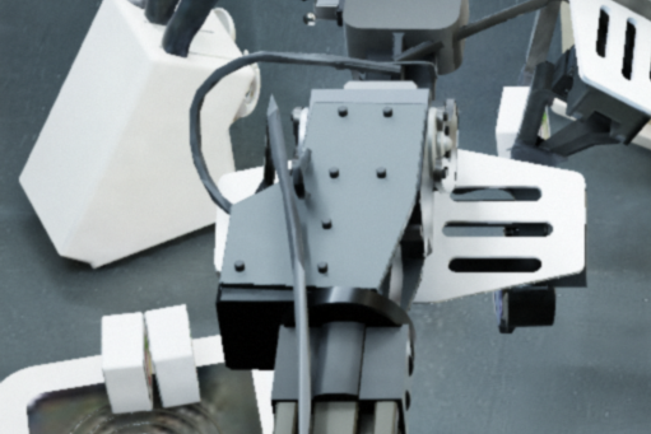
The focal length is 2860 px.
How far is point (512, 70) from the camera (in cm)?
169.4
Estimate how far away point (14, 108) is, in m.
1.701
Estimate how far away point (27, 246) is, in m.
1.615
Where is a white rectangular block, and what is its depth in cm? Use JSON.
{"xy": [126, 382], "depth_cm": 145.2}
